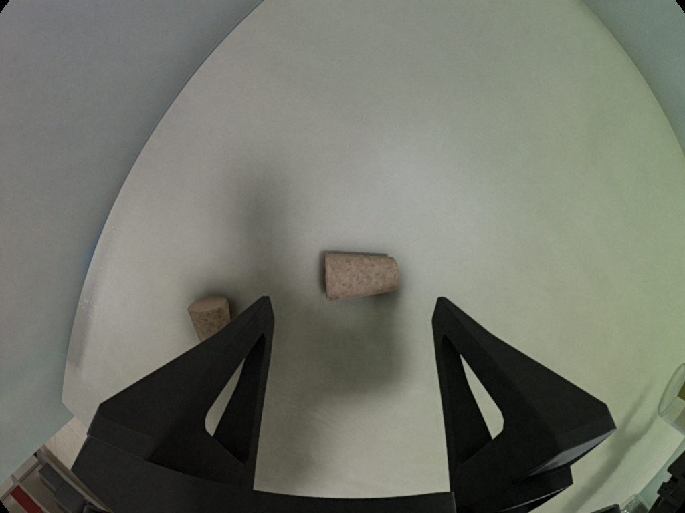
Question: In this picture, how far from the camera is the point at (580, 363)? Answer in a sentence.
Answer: The point at (580, 363) sits 160 millimetres from the camera.

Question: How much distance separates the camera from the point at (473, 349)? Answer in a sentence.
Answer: From where the picture was taken, the point at (473, 349) is about 73 millimetres away.

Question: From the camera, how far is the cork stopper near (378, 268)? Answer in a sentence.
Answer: The depth of the cork stopper near (378, 268) is 130 millimetres.

